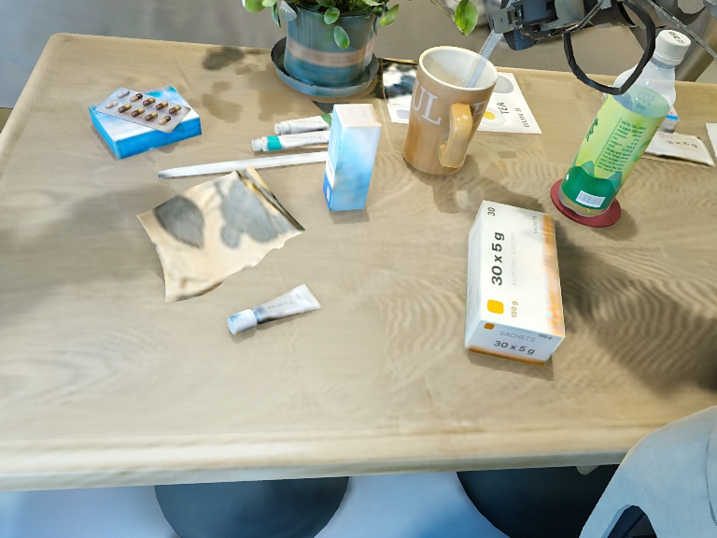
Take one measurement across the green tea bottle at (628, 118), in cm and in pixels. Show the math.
Physical size ≈ 18.5 cm
Edges: (573, 210), (663, 62)
Apparent size = √((663 − 573)² + (210 − 62)²) = 173 px
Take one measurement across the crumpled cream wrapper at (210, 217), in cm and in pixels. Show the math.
Physical size ≈ 9.9 cm
Edges: (194, 186), (238, 271)
Apparent size = √((238 − 194)² + (271 − 186)²) = 96 px
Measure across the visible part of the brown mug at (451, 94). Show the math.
Physical size ≈ 14.9 cm
Edges: (432, 174), (463, 48)
Apparent size = √((463 − 432)² + (174 − 48)²) = 130 px
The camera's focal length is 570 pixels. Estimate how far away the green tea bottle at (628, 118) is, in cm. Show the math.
Depth = focal length × physical size / apparent size = 570 × 18.5 / 173 = 61.0 cm
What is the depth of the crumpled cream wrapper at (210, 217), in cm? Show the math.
Depth = focal length × physical size / apparent size = 570 × 9.9 / 96 = 58.8 cm
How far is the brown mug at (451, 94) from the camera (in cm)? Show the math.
Depth = focal length × physical size / apparent size = 570 × 14.9 / 130 = 65.3 cm
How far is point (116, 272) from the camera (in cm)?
55.1
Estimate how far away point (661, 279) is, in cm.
64.6
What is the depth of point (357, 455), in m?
0.468
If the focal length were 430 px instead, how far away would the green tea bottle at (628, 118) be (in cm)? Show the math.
Depth = focal length × physical size / apparent size = 430 × 18.5 / 173 = 46.0 cm
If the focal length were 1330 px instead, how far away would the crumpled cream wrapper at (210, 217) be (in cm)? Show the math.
Depth = focal length × physical size / apparent size = 1330 × 9.9 / 96 = 137.2 cm
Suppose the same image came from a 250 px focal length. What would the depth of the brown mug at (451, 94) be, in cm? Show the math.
Depth = focal length × physical size / apparent size = 250 × 14.9 / 130 = 28.7 cm
